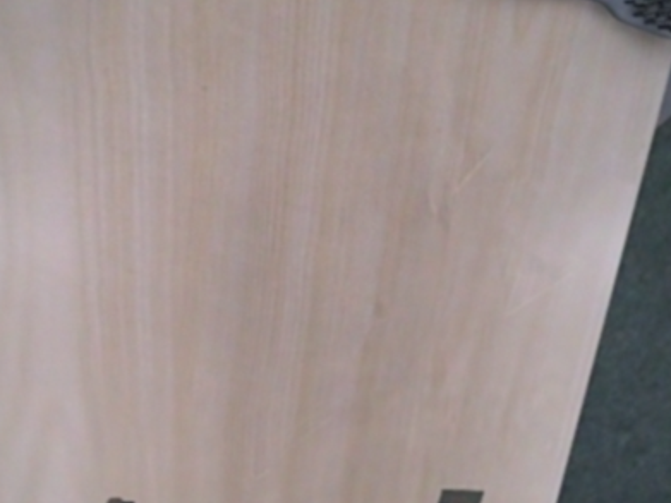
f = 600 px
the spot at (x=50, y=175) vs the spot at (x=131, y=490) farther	the spot at (x=131, y=490)
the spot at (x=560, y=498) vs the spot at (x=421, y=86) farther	the spot at (x=560, y=498)
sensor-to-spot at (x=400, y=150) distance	0.246 m
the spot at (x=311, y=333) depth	0.258 m
